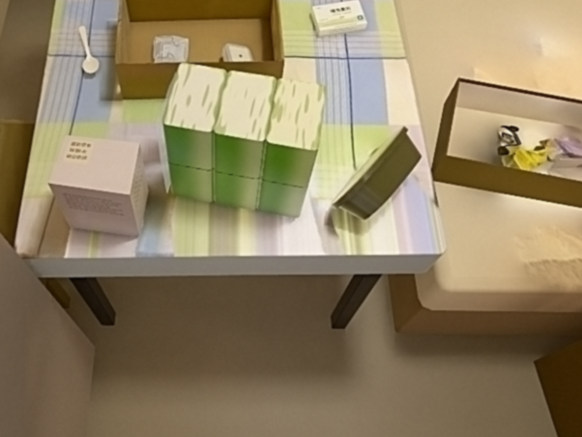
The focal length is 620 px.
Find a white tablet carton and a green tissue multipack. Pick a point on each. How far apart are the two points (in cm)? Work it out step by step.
White tablet carton: pixel (353, 14), depth: about 140.2 cm
Green tissue multipack: pixel (232, 117), depth: about 99.3 cm
Gap in the image plane: about 37.5 cm
Depth gap = 140.2 - 99.3 = 40.9 cm
Straight-line distance = sqrt(gap in the image plane^2 + depth gap^2) = sqrt(37.5^2 + 40.9^2) = 55.5 cm
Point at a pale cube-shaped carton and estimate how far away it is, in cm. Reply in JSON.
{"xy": [94, 182], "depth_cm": 102.0}
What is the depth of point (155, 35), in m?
1.404
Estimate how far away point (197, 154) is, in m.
1.048
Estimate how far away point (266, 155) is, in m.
1.007
